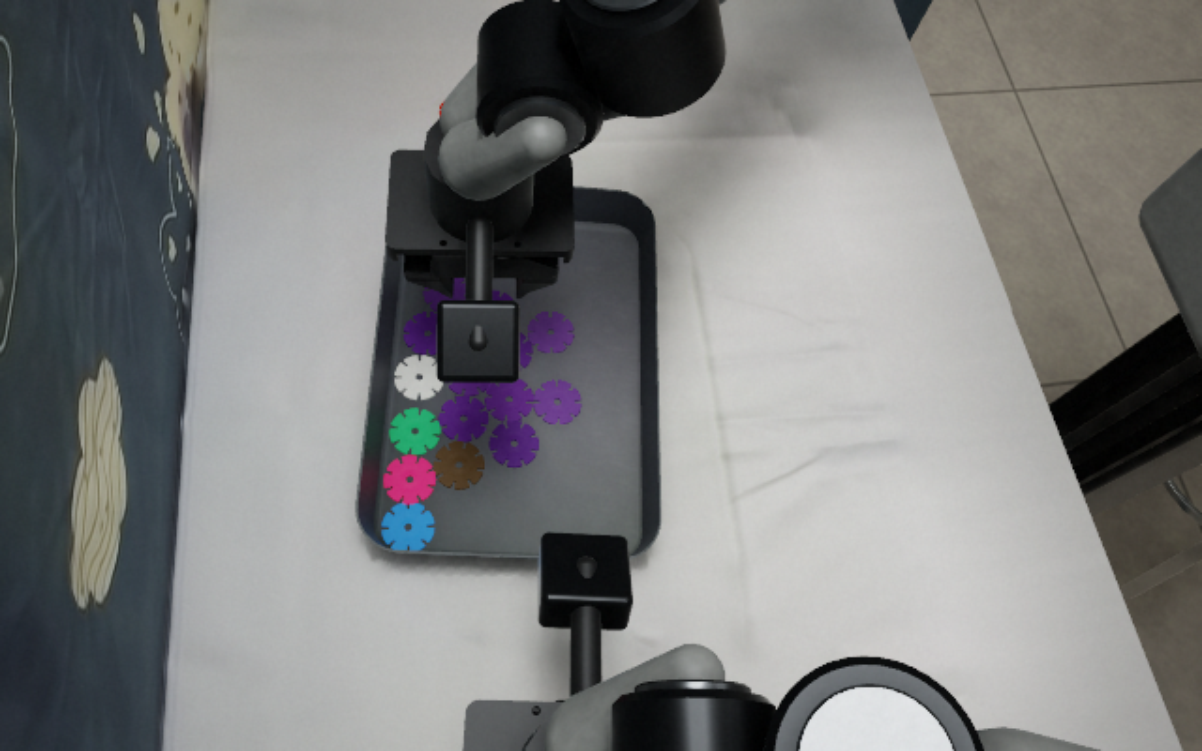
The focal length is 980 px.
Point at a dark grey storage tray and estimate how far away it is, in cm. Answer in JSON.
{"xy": [594, 455], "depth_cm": 64.8}
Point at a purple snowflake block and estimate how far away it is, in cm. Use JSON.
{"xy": [545, 340], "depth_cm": 67.6}
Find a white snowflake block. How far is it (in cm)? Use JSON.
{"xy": [421, 368], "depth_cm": 65.4}
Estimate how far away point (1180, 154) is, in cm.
185.7
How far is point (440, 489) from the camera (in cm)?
62.4
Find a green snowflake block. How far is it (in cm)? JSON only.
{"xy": [414, 415], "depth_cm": 64.0}
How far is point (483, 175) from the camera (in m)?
0.463
